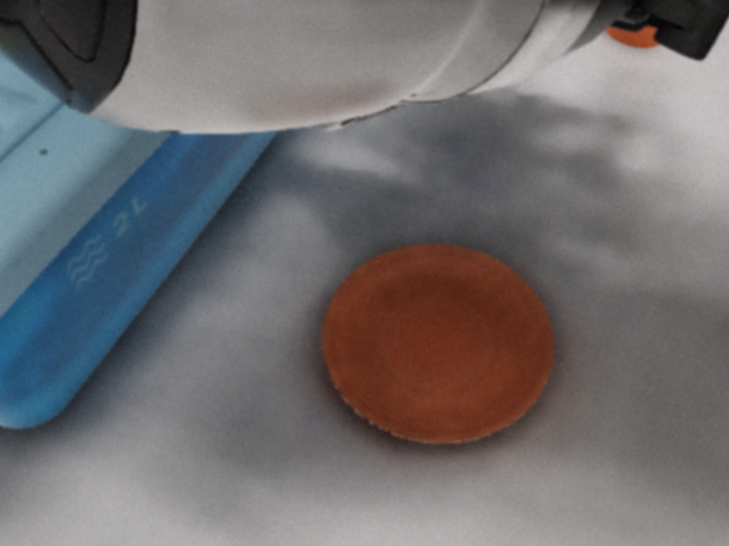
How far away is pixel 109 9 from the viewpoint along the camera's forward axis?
0.099m

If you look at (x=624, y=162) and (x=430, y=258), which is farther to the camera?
(x=624, y=162)

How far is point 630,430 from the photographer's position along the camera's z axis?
263mm

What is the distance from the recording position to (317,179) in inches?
13.81

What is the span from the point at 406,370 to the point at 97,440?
5.06 inches

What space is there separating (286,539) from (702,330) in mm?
202

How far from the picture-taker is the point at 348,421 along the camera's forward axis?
10.57 inches

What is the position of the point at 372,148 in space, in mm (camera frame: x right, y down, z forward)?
(5, -67, 364)

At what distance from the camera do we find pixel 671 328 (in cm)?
29.1

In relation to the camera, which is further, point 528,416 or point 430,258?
point 430,258

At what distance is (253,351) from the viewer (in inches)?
11.41

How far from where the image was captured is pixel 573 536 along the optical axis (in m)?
0.238

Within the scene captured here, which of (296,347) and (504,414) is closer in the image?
(504,414)

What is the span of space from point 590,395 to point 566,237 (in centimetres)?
8.6

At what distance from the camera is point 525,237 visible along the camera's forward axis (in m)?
0.325

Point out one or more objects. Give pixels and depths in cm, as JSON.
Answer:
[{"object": "orange plate", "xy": [435, 316], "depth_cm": 29.3}]

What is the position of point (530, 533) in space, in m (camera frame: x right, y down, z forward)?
(0.062, 0.098, 0.239)

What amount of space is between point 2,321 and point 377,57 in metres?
0.152
